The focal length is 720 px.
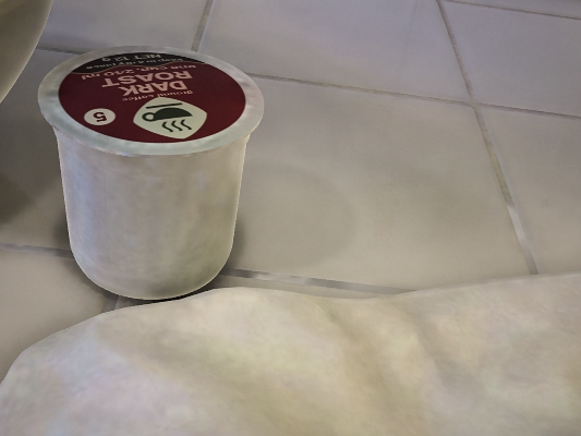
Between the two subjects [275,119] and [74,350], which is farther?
[275,119]

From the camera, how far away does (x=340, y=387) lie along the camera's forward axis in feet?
0.483

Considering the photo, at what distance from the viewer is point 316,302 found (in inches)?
6.49

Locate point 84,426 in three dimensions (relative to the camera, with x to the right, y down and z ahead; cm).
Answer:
(-3.6, 3.7, 12.8)

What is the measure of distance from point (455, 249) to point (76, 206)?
0.106 m

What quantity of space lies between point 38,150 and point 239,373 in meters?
0.113

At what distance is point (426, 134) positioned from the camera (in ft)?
0.843

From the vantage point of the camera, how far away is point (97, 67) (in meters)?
0.167

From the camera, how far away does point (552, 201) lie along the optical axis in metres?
0.233

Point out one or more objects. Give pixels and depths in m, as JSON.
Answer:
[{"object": "coffee pod", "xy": [179, 166], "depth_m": 0.148}]

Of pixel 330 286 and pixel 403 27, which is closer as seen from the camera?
pixel 330 286

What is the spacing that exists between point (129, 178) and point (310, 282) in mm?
60

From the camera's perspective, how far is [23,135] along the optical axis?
0.224 meters

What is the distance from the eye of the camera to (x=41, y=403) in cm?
13.1

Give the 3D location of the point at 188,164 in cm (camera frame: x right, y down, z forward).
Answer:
(-2.1, -1.1, 14.9)

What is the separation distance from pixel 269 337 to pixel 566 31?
0.274 metres

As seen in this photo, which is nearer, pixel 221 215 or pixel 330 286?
pixel 221 215

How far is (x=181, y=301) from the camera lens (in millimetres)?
156
